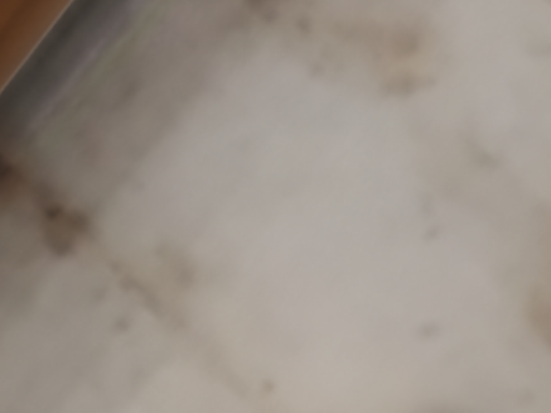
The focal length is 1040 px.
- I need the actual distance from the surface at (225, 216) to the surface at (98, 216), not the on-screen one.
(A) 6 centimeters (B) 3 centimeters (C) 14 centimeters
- B
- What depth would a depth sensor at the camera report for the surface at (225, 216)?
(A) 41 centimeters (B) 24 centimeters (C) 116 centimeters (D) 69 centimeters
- B
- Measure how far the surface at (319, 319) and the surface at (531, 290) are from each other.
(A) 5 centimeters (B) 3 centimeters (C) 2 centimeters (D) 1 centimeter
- A
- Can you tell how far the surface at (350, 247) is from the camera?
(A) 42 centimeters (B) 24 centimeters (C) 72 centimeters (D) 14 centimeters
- B
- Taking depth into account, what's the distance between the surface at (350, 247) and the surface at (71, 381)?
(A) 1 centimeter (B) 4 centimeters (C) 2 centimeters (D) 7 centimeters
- D
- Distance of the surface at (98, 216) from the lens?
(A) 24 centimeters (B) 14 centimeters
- A
